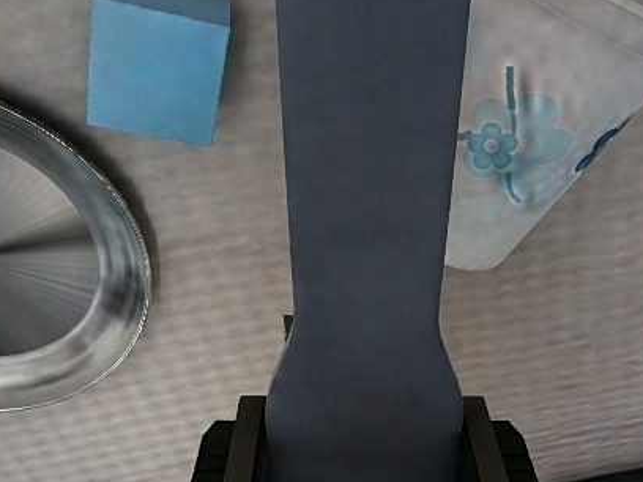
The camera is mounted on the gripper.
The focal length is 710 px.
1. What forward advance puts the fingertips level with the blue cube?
8.8 cm.
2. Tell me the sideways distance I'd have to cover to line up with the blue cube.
5.4 cm left.
